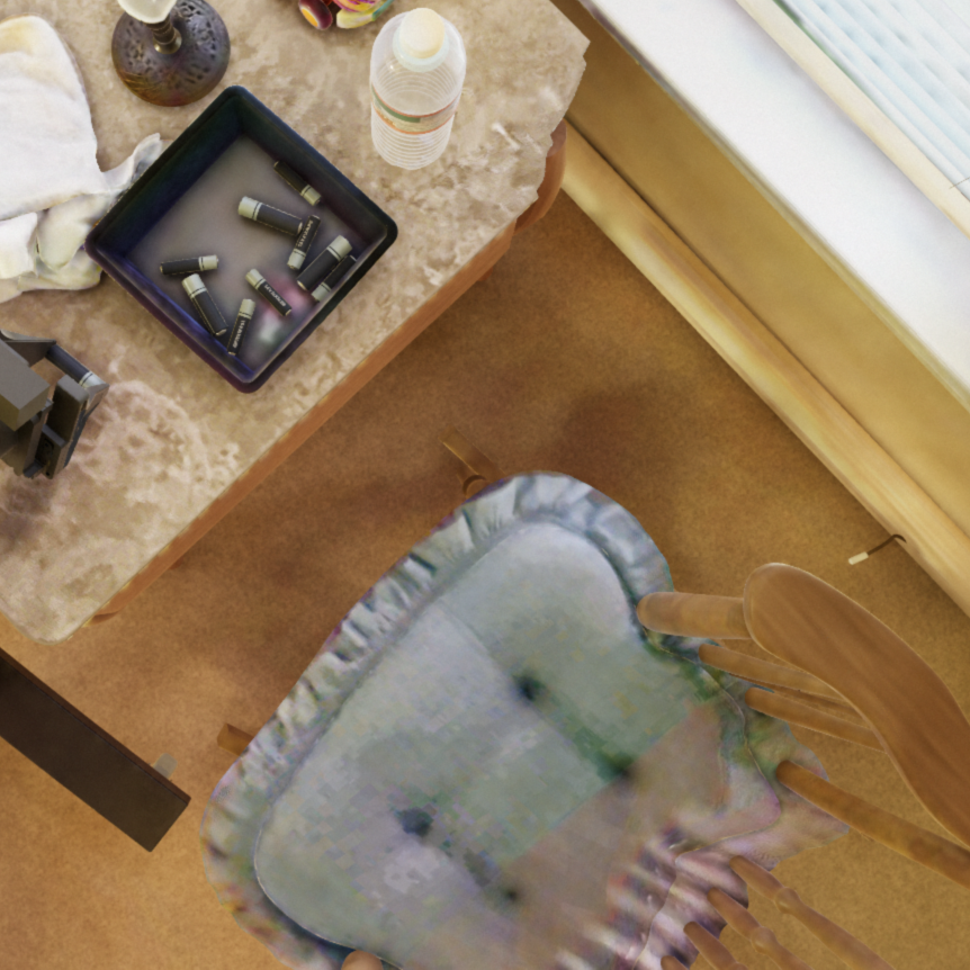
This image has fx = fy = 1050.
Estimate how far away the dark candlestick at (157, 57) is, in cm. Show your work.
Real span ≈ 9.4 cm
Edges: (117, 74), (227, 28)
Span in the image = sqrt((227 - 117)^2 + (74 - 28)^2) = 119 px
Depth = focal length * real span / span in the image = 1050 * 9.4 / 119 = 82.9 cm
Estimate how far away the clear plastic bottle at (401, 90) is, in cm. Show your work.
Real span ≈ 6.3 cm
Edges: (370, 90), (461, 90)
Span in the image = 461 - 370 = 91 px
Depth = focal length * real span / span in the image = 1050 * 6.3 / 91 = 72.7 cm
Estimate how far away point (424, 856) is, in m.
0.915
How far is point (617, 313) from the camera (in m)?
1.418
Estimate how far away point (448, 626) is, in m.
0.924
